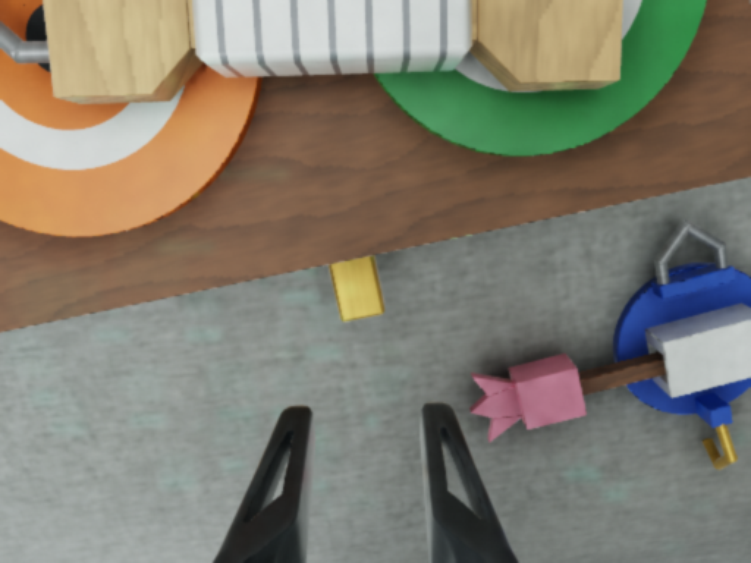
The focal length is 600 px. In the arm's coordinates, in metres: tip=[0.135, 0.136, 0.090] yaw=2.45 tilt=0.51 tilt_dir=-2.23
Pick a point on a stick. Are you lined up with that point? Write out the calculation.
Stick: at (651, 368)
Where the gripper would land: (378, 338)
Offset right in the image ~ 0.076 m
Offset up in the image ~ -0.006 m
Image right, in the arm's axes = (cos(yaw), sin(yaw)) = (cos(2.45), sin(2.45)) = (-0.770, 0.638)
Image up, in the arm's axes = (-sin(yaw), cos(yaw)) = (-0.638, -0.770)
Move = offset right * image right + offset up * image up = 0.076 * (-0.770, 0.638) + (-0.006) * (-0.638, -0.770) = (-0.055, 0.053) m
Goal = tip + move = (0.135, 0.136) + (-0.055, 0.053) = (0.080, 0.189) m
Distance to move = sqrt((-0.055)**2 + 0.053**2) = 0.076 m
Lined up (within 0.02 m)? 0.076 >= 0.02, so no
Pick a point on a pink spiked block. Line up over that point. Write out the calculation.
Pink spiked block: at (558, 402)
Where the gripper would land: (378, 338)
Offset right in the image ~ 0.050 m
Offset up in the image ~ -0.015 m
Image right, in the arm's axes = (cos(yaw), sin(yaw)) = (cos(2.45), sin(2.45)) = (-0.770, 0.638)
Image up, in the arm's axes = (-sin(yaw), cos(yaw)) = (-0.638, -0.770)
Move = offset right * image right + offset up * image up = 0.050 * (-0.770, 0.638) + (-0.015) * (-0.638, -0.770) = (-0.029, 0.043) m
Goal = tip + move = (0.135, 0.136) + (-0.029, 0.043) = (0.106, 0.179) m
Distance to move = sqrt((-0.029)**2 + 0.043**2) = 0.052 m
Lined up before moving (within 0.02 m)? 0.052 >= 0.02, so no
